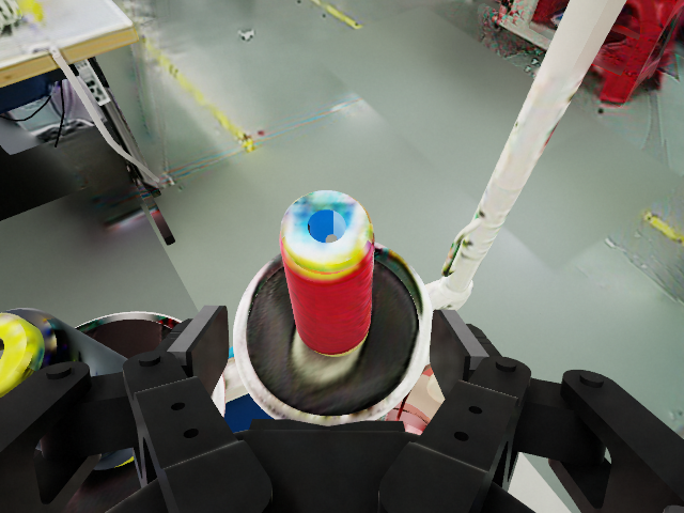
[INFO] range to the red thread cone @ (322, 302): 7.7 inches.
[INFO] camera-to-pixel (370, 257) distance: 7.2 inches.
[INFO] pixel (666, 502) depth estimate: 2.8 inches.
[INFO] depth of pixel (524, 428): 4.1 inches.
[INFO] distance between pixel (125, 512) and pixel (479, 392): 2.6 inches.
